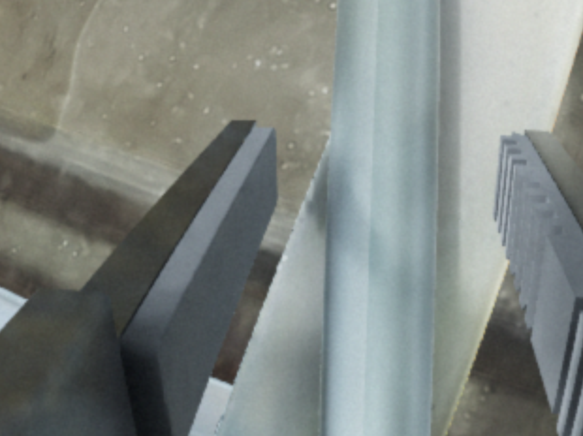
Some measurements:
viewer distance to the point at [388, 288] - 4.1 in
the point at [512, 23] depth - 5.1 in
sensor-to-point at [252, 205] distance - 3.3 in
